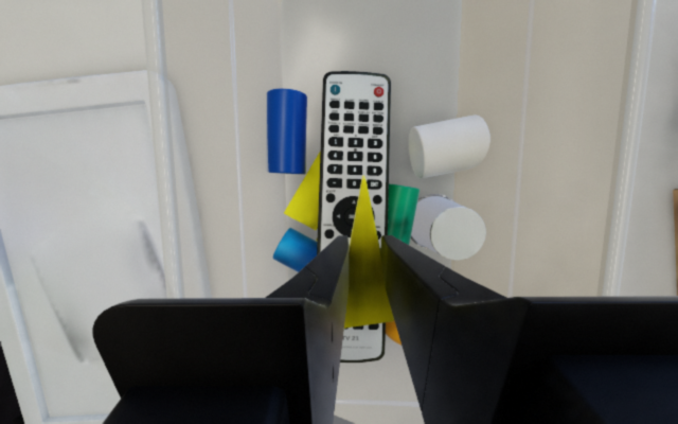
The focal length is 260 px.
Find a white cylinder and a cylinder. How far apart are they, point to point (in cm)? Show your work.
White cylinder: pixel (463, 226), depth: about 17.3 cm
Cylinder: pixel (291, 158), depth: about 19.3 cm
Gap in the image plane: about 12.6 cm
Depth gap = 19.3 - 17.3 = 2.0 cm
Straight-line distance = sqrt(gap in the image plane^2 + depth gap^2) = sqrt(12.6^2 + 2.0^2) = 12.8 cm
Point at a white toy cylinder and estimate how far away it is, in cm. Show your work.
Pixel: (459, 146)
Edges: (444, 121), (454, 171)
Span in the image = sqrt((454 - 444)^2 + (171 - 121)^2) = 51 px
Actual span: about 3.7 cm
Depth = focal length * actual span / span in the image = 260 * 3.7 / 51 = 18.9 cm
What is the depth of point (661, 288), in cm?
22.7
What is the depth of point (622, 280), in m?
0.227
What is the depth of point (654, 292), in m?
0.228
